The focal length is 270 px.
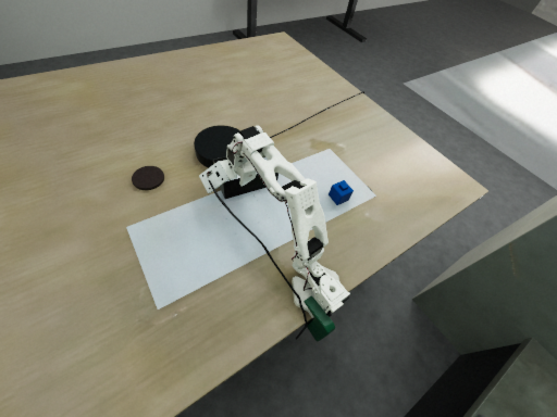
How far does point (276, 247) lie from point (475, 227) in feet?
5.411

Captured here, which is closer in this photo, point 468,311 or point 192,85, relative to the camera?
point 192,85

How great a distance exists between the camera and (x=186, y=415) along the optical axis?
3.324 ft

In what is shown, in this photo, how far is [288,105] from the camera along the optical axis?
37.25 inches

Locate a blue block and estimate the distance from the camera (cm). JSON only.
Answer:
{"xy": [341, 190], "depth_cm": 68.4}

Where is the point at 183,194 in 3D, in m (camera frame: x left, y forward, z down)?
(0.240, 0.678, -0.034)

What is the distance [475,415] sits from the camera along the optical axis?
30.71 inches

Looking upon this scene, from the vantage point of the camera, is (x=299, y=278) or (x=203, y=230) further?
(x=203, y=230)

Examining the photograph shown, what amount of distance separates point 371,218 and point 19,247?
794 mm

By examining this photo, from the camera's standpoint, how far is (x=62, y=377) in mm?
442

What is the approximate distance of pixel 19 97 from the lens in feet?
2.677

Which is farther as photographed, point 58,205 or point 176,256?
point 58,205

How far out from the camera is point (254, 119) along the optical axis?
88.0cm

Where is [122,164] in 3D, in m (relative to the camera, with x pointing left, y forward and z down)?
(0.413, 0.712, -0.116)

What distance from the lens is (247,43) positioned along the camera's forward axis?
46.23 inches

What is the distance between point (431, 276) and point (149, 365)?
1456 mm

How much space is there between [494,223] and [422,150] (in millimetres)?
1282

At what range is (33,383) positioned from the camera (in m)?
0.433
